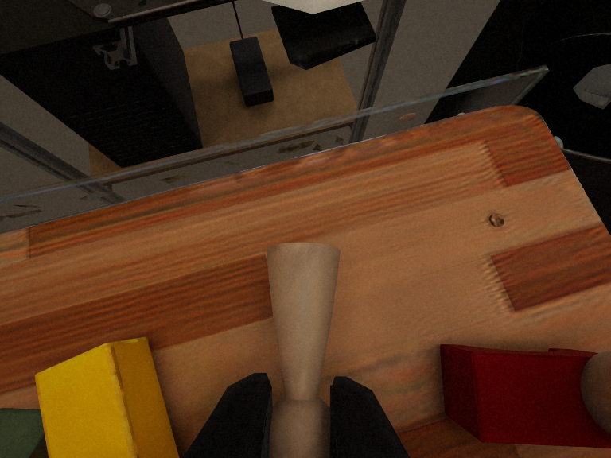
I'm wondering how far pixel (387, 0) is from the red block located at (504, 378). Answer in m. approximately 0.415 metres
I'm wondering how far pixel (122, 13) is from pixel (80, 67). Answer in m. approximately 0.275 metres
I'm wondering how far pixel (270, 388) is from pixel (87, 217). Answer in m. approximately 0.141 metres
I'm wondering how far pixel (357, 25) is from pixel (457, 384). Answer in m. approximately 0.231 metres
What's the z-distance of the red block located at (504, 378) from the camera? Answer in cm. approximately 10.7 centimetres
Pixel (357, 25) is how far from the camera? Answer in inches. approximately 8.4 inches
